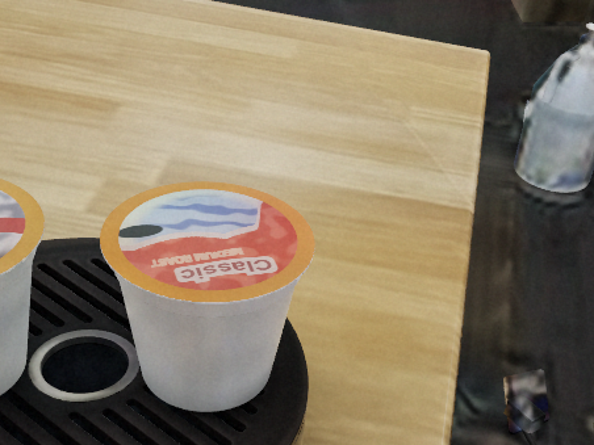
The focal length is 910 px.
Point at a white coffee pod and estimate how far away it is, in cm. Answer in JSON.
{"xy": [170, 250], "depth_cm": 21.3}
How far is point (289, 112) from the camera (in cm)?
43.5
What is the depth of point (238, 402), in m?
0.23
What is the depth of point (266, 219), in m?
0.23
